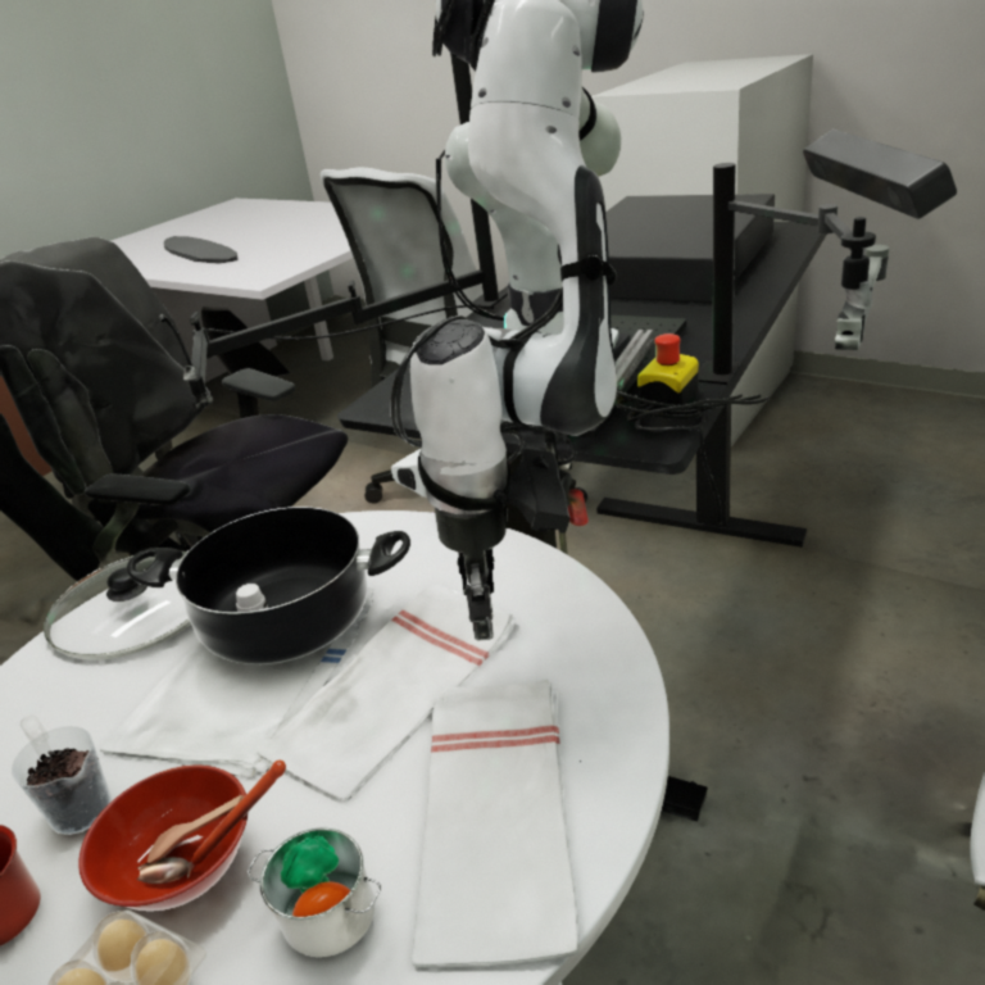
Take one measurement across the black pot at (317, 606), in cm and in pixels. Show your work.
Real size ≈ 29.4 cm
Edges: (187, 615), (410, 541)
Apparent size = √((410 − 187)² + (615 − 541)²) = 235 px
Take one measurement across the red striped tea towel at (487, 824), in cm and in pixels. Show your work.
Real size ≈ 14.3 cm
Edges: (424, 829), (566, 819)
Apparent size = √((566 − 424)² + (829 − 819)²) = 142 px
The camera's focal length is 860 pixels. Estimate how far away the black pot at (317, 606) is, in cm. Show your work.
Depth = focal length × real size ÷ apparent size = 860 × 29.4 ÷ 235 = 107.6 cm
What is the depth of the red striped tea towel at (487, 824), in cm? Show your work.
Depth = focal length × real size ÷ apparent size = 860 × 14.3 ÷ 142 = 86.6 cm
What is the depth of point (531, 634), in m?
1.118
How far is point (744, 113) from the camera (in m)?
2.329
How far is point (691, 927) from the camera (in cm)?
148.2
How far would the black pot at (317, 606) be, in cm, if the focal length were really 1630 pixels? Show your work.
Depth = focal length × real size ÷ apparent size = 1630 × 29.4 ÷ 235 = 203.9 cm
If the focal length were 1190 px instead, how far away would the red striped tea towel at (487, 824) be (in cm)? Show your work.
Depth = focal length × real size ÷ apparent size = 1190 × 14.3 ÷ 142 = 119.8 cm
